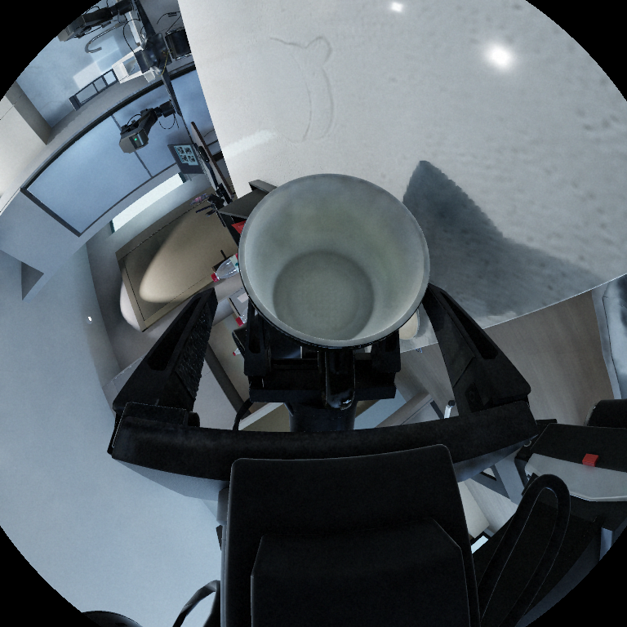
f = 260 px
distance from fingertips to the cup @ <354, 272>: 83mm.
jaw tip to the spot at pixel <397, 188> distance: 96mm.
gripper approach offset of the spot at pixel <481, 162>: 13mm.
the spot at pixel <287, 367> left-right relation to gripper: Left.
